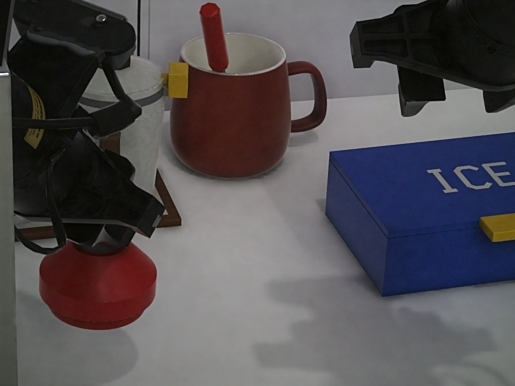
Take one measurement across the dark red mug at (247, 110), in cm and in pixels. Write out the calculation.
True span: about 11.4 cm
Edges: (235, 178), (261, 36)
Span in the image = sqrt((261 - 235)^2 + (178 - 36)^2) = 144 px
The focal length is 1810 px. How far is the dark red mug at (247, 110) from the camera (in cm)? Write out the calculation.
Depth = focal length * true span / span in the image = 1810 * 11.4 / 144 = 143.3 cm
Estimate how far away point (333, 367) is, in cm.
114.9
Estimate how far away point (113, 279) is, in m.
1.068
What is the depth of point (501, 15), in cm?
88.3
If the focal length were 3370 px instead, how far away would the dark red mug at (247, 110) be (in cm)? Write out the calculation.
Depth = focal length * true span / span in the image = 3370 * 11.4 / 144 = 266.8 cm
